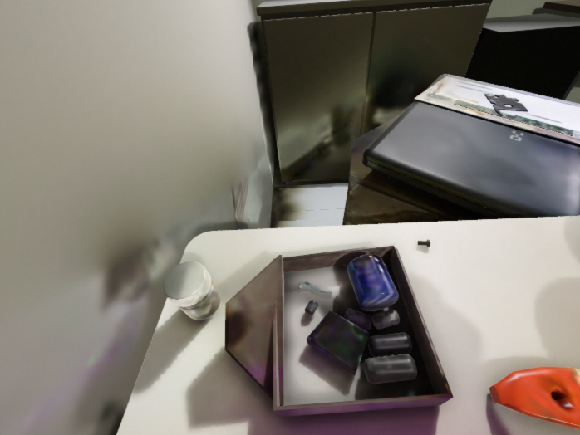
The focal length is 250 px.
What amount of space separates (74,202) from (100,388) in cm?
14.8

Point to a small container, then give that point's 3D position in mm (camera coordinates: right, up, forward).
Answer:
[199, 290], at (-48, -39, 137)

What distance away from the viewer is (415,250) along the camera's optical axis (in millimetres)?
176

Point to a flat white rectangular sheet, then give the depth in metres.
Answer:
[562,127], 0.380 metres

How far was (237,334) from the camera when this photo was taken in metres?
0.127

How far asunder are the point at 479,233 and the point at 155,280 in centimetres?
31.4

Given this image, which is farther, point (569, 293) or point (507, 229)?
point (507, 229)

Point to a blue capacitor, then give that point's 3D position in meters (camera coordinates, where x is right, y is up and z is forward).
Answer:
(375, 288), at (0.046, -0.038, 0.134)

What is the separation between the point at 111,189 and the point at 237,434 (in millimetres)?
217

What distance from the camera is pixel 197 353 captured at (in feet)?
0.477

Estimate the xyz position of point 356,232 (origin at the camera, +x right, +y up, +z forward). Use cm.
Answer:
(5.1, -1.1, 19.2)

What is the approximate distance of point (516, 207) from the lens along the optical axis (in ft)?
0.927

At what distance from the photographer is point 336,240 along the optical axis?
7.43 inches

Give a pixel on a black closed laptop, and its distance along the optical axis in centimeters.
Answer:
[494, 163], 33.3 centimeters

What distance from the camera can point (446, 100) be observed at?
448 mm

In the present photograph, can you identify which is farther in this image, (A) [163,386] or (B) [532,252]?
(B) [532,252]

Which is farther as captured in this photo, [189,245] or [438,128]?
[438,128]

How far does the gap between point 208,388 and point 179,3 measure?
0.518 m

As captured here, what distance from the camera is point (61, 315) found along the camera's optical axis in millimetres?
179

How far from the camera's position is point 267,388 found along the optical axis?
12.2 cm

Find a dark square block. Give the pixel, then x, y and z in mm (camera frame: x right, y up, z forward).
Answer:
[334,331], at (24, -61, 135)

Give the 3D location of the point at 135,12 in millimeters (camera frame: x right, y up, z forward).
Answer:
(-169, 225, 286)
